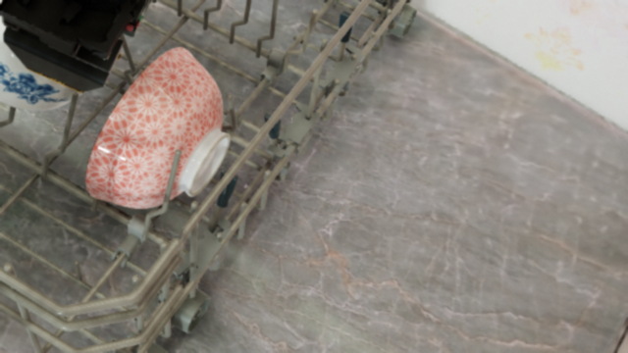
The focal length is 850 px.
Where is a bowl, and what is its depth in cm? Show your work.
Pixel: (151, 103)
Edge pixels: (121, 205), (209, 73)
Span in the image = sqrt((209 - 121)^2 + (205 - 73)^2) = 159 px
Physical span ≈ 10.3 cm
Distance = focal length * physical span / span in the image = 850 * 10.3 / 159 = 55.1 cm
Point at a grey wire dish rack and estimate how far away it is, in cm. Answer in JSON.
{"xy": [179, 310], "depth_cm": 56.3}
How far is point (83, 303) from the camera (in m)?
0.423
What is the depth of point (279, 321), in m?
0.602
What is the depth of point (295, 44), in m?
0.692
